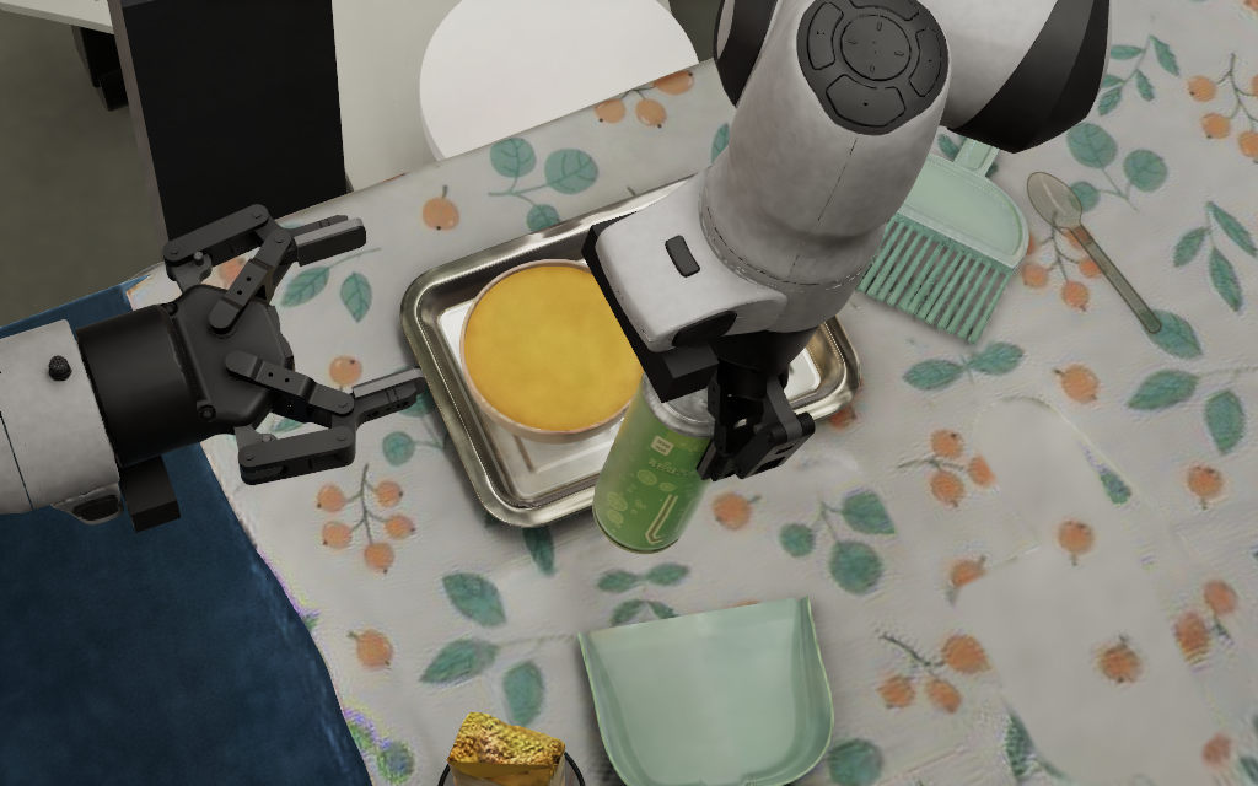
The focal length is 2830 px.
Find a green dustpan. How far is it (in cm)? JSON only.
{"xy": [666, 730], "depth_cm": 166.3}
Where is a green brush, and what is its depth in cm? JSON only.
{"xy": [977, 215], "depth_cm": 181.5}
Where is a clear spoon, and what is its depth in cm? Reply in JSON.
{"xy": [1043, 198], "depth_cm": 182.9}
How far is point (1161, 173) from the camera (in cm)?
184.3
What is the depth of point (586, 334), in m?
1.72
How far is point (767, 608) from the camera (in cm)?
169.8
